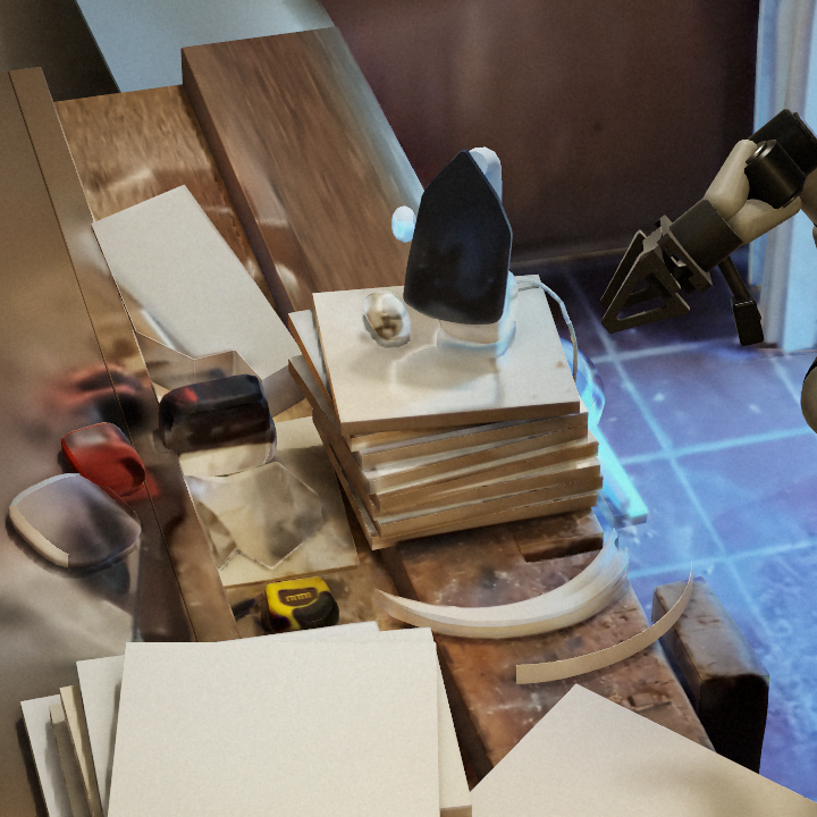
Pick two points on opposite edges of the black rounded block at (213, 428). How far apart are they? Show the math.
Physical span ≈ 12.9 cm
Edges: (161, 439), (272, 416)
Span in the image = √((272 − 161)² + (439 − 416)²) = 113 px
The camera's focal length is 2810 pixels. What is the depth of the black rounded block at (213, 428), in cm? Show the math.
Depth = focal length × physical span ÷ span in the image = 2810 × 12.9 ÷ 113 = 320.8 cm
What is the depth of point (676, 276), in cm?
264.2
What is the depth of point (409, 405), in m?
3.02
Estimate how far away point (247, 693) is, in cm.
269.1
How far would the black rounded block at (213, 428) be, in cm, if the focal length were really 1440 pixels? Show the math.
Depth = focal length × physical span ÷ span in the image = 1440 × 12.9 ÷ 113 = 164.4 cm
